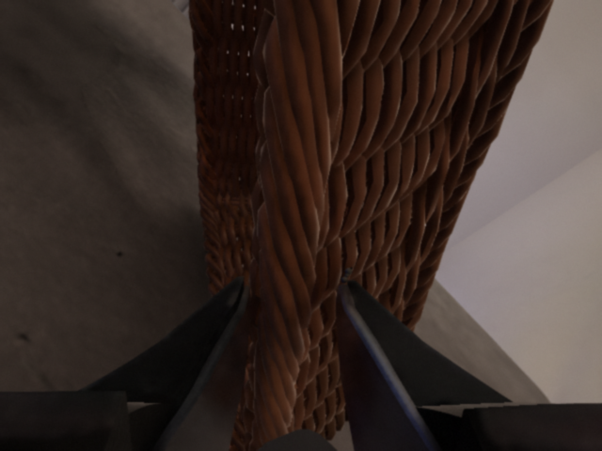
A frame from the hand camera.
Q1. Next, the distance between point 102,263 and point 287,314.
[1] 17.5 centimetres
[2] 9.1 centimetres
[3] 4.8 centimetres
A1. 1

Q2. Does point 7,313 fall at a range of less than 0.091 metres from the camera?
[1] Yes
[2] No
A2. 2

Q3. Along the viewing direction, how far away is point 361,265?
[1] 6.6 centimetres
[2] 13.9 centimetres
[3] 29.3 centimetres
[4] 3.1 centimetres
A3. 2

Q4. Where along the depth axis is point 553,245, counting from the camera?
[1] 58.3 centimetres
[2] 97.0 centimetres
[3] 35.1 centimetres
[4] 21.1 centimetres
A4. 2

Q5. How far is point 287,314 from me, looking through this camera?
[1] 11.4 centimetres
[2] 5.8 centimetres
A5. 1

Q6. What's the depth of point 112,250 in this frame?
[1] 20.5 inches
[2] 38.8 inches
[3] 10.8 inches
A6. 3

